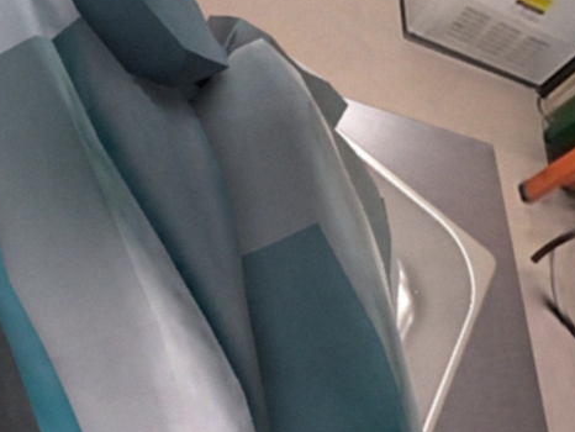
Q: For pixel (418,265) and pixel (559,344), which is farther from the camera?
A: pixel (559,344)
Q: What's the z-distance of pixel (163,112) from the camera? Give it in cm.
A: 5.9
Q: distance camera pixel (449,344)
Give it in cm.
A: 44.4
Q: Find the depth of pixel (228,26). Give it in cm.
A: 7.8
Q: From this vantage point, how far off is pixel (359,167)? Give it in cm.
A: 9.0
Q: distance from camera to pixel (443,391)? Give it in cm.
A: 41.3
